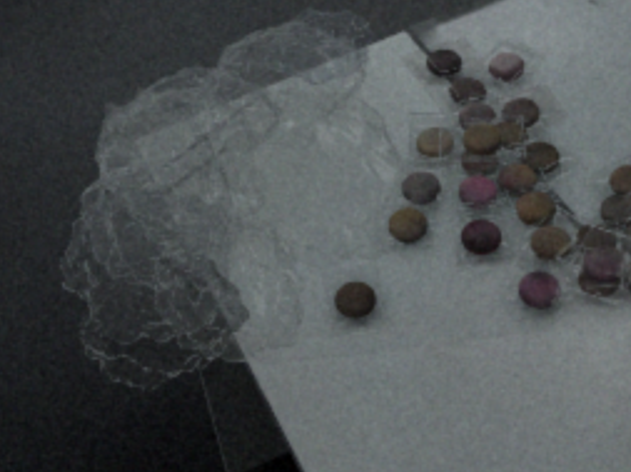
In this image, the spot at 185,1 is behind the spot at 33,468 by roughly 76 cm.
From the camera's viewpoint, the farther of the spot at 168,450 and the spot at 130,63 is the spot at 130,63.
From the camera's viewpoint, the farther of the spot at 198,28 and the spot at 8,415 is the spot at 198,28.
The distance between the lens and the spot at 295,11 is 277 cm.
